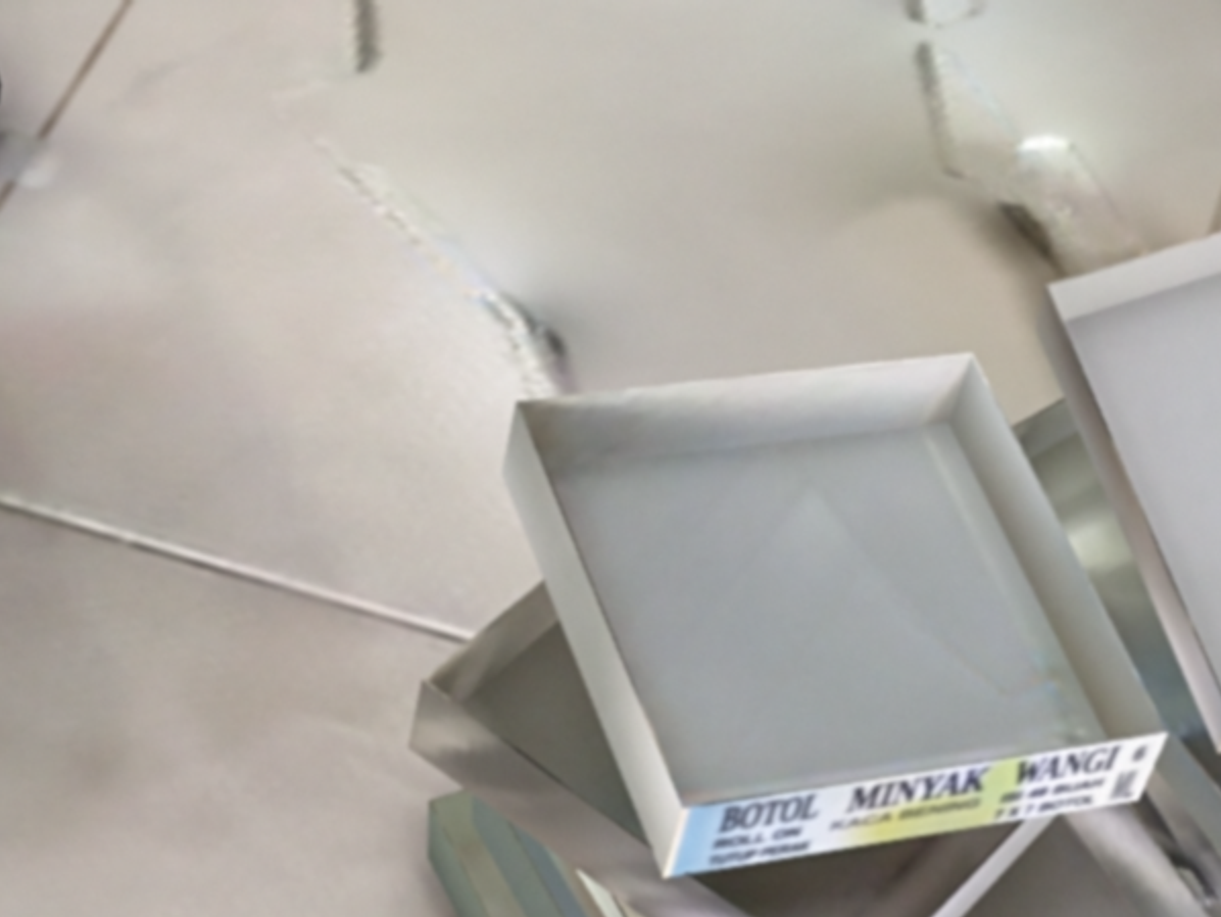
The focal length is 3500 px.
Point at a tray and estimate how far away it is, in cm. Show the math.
Pixel: (807, 532)
Endpoints: (569, 642), (1078, 559)
Span in the image = √((1078 − 569)² + (642 − 559)²) = 516 px
True span ≈ 14.9 cm
Distance from the camera = focal length × true span ÷ span in the image = 3500 × 14.9 ÷ 516 = 101.1 cm
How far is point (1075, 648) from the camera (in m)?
0.991
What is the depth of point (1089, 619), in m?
0.980
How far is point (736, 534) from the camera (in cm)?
99.8
